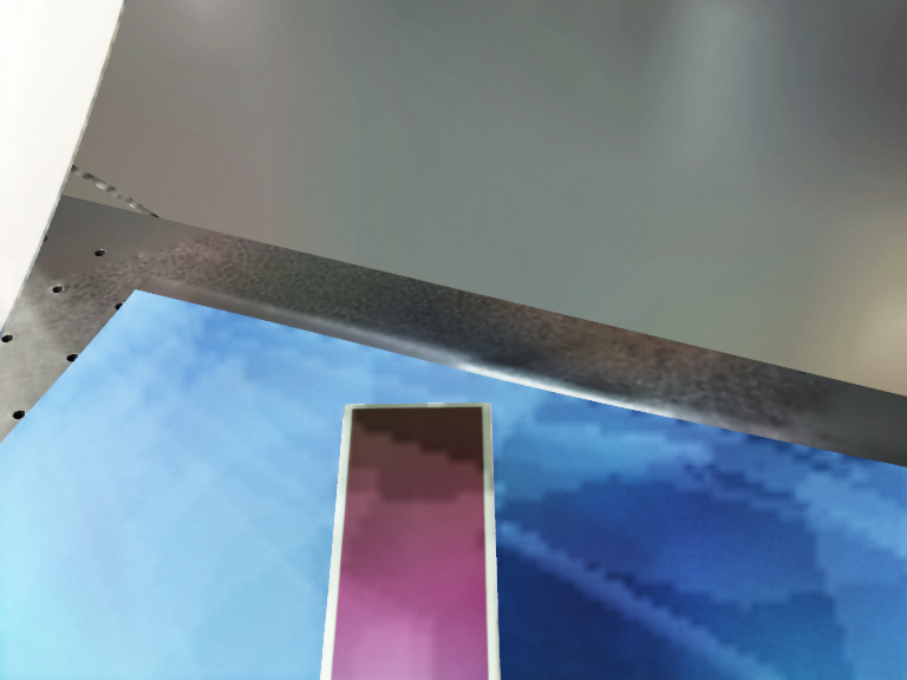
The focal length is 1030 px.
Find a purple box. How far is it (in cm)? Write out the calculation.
Location: (408, 524)
Edge pixels: (333, 541), (495, 541)
Apparent size = 495 - 333 = 162 px
True size ~ 3.7 cm
Depth = focal length * true size / apparent size = 1030 * 3.7 / 162 = 23.5 cm
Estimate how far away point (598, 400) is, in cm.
35.3
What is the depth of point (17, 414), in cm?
36.0
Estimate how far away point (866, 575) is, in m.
0.30
